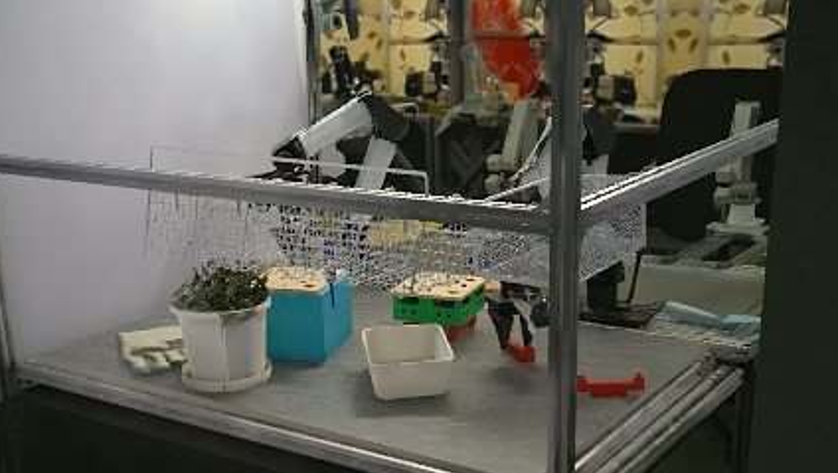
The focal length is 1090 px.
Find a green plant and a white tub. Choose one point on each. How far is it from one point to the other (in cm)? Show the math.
Green plant: at (230, 309), depth ≈ 188.2 cm
White tub: at (425, 363), depth ≈ 181.5 cm
Gap in the image plane ≈ 34.8 cm
Depth gap = 188.2 - 181.5 = 6.7 cm
Distance = √(gap in the image plane² + depth gap²) = √(34.8² + 6.7²) = 35.4 cm
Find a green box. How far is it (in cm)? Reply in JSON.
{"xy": [429, 311], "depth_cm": 209.9}
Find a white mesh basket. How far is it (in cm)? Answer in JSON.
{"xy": [538, 282], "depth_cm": 142.9}
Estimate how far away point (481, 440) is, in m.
1.671
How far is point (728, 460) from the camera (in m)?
3.307
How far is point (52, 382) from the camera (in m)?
2.085
